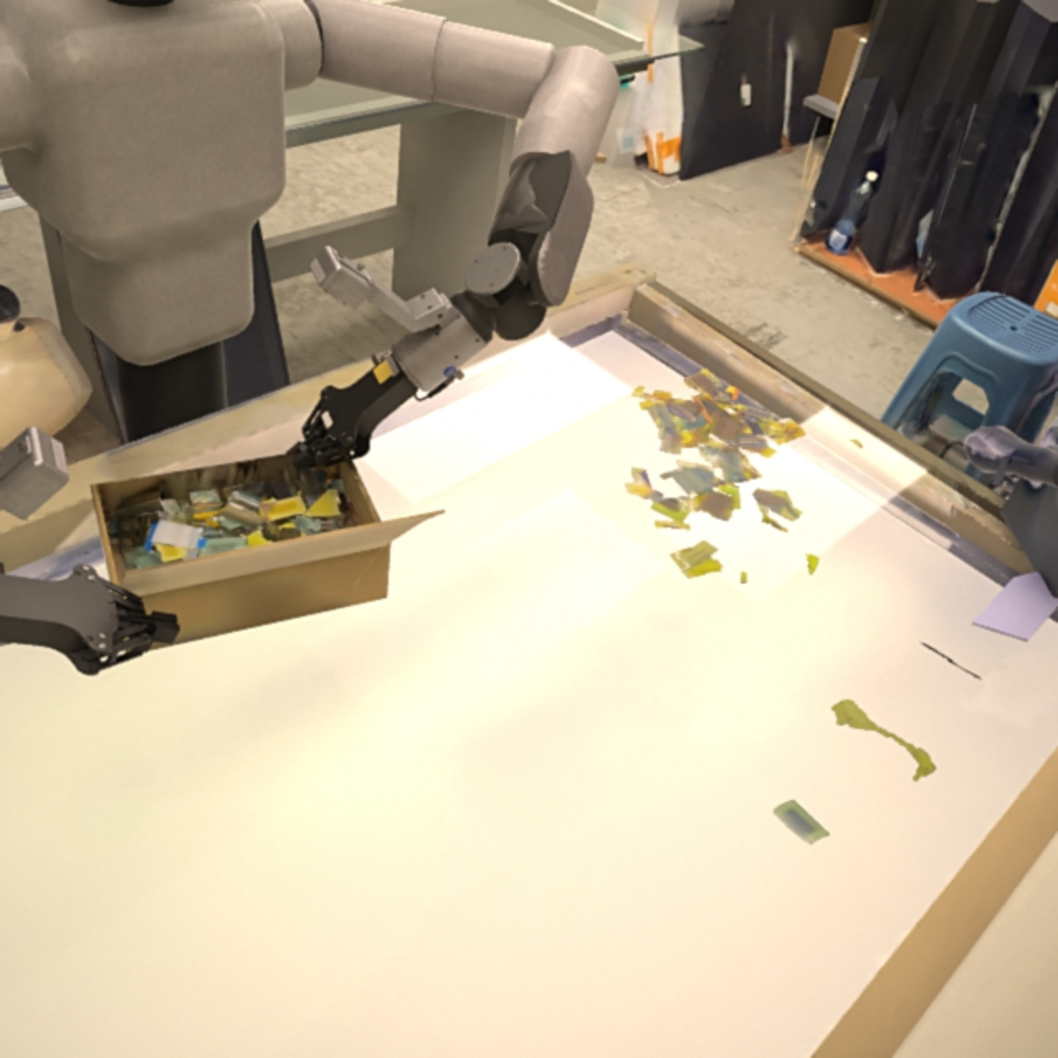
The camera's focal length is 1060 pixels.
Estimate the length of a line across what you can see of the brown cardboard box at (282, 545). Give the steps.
Physical size ≈ 23.6 cm
Opposite edges: (124, 581), (444, 510)
Size in pixels = √((444 − 124)² + (581 − 510)²) = 328 px
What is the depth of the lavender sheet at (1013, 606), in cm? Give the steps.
Physical size ≈ 5.2 cm
Opposite edges: (999, 593), (1037, 628)
Size in pixels = √((1037 − 999)² + (628 − 593)²) = 52 px
Depth = focal length × physical size / size in pixels = 1060 × 5.2 / 52 = 106.0 cm
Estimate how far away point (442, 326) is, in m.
0.987
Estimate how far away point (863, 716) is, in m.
0.992
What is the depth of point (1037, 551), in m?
1.184
